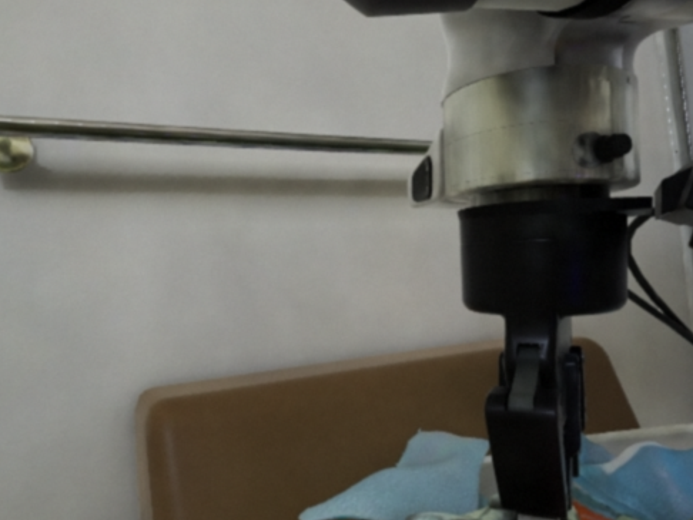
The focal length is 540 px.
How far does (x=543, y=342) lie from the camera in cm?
22.5

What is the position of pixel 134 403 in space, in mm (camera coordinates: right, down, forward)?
(-226, 154, 563)

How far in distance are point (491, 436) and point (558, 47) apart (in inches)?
6.20

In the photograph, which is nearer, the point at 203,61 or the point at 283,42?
the point at 203,61

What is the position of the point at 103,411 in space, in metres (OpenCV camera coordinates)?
(-0.253, 0.158, 0.550)

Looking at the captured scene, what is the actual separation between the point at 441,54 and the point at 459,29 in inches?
23.09

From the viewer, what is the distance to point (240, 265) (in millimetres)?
630

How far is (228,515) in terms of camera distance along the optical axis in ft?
1.391

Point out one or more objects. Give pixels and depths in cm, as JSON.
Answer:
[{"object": "light blue cloth", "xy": [445, 477], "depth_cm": 33.6}]

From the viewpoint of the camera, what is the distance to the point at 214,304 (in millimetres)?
612

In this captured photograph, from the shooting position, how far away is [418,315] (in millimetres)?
728

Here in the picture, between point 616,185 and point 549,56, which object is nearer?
point 549,56

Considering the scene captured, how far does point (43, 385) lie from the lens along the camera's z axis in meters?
0.529

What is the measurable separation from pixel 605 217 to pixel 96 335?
504 mm

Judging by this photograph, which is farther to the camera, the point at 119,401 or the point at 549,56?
the point at 119,401

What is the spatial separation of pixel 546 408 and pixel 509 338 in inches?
1.56

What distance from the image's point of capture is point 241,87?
2.154ft

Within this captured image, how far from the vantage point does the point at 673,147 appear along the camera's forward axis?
993 millimetres
